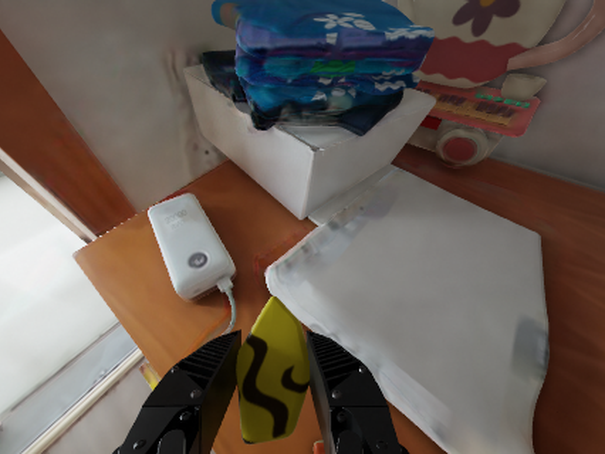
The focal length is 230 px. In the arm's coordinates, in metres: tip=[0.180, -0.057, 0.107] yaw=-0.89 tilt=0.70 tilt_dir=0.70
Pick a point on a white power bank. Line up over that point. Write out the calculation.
White power bank: pixel (181, 219)
Where the gripper would land: (278, 369)
Offset right in the image ~ -0.134 m
Offset up in the image ~ 0.169 m
Image right, in the arm's axes = (cos(yaw), sin(yaw)) = (cos(-0.89), sin(-0.89)) = (0.629, -0.777)
Image up, in the arm's axes = (-sin(yaw), cos(yaw)) = (0.777, 0.629)
Move = offset right * image right + offset up * image up = -0.134 * (0.629, -0.777) + 0.169 * (0.777, 0.629) = (0.047, 0.210) m
Target = tip + move = (0.180, -0.057) + (0.047, 0.210) = (0.227, 0.153) m
Distance to move = sqrt(0.047**2 + 0.210**2) = 0.215 m
Lined up already (within 0.02 m)? 0.215 >= 0.02, so no
